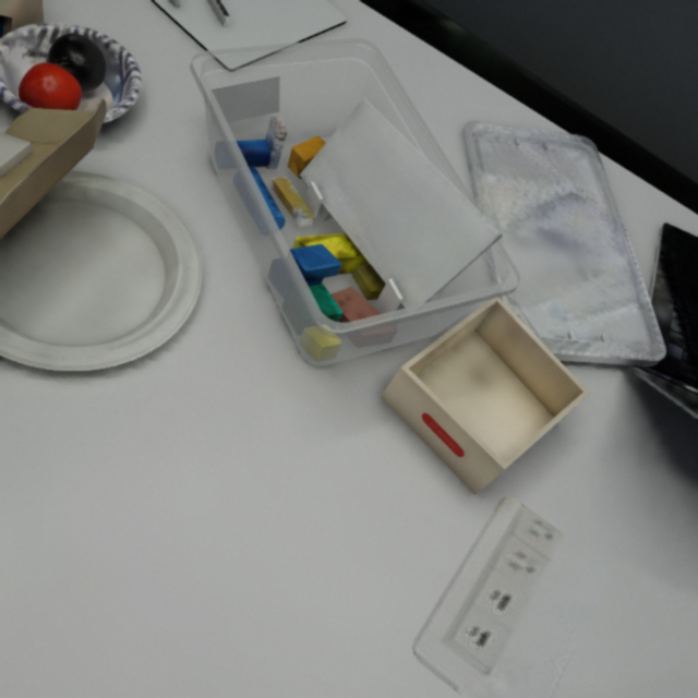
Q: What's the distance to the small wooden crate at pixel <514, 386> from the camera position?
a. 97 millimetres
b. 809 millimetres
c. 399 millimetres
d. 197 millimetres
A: b
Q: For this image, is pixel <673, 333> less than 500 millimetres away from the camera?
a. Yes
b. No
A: b
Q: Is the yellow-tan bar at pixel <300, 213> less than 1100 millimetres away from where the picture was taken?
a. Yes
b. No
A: a
